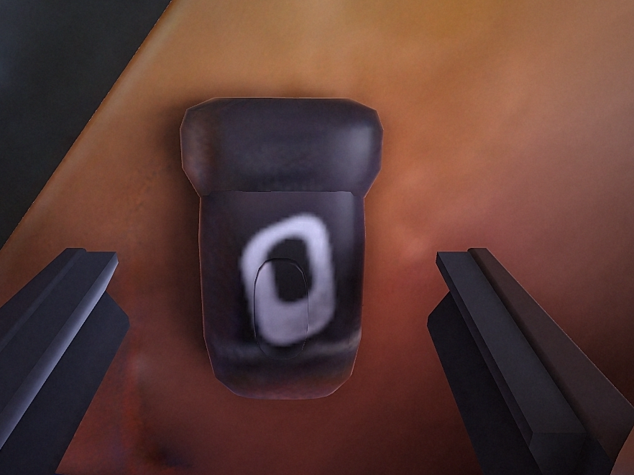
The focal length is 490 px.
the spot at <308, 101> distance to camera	12 cm
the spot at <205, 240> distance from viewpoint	13 cm
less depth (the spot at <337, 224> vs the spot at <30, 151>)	the spot at <337, 224>
